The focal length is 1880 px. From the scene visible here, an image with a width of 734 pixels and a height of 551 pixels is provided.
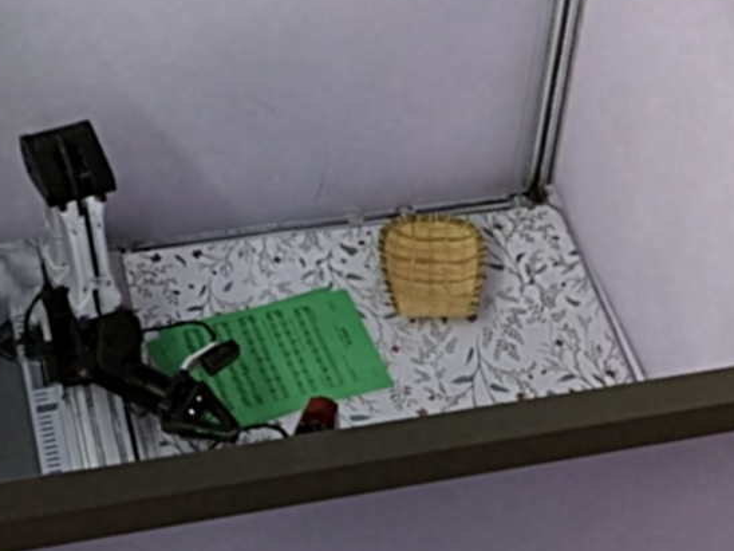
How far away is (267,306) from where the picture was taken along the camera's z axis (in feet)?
9.339

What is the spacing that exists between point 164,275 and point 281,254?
18.6 centimetres

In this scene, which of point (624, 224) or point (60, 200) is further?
point (624, 224)

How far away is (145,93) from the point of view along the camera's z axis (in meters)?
2.782

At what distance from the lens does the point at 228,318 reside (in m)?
2.824

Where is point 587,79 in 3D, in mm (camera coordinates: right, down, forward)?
(337, -300, 2884)

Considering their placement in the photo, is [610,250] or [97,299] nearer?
[97,299]

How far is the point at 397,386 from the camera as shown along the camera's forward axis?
2753 mm

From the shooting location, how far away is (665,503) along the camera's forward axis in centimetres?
165.2

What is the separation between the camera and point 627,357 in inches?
111.81

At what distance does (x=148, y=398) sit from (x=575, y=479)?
1.031 meters

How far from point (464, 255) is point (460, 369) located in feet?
0.729

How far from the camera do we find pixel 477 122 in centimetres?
298.6

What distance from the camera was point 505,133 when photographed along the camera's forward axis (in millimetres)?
3017

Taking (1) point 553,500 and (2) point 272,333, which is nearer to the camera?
(1) point 553,500

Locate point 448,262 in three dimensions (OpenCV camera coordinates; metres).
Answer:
(0.126, -0.021, 2.930)

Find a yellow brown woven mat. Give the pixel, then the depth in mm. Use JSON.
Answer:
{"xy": [433, 266], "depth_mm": 2928}

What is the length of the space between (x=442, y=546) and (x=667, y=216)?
44.71 inches
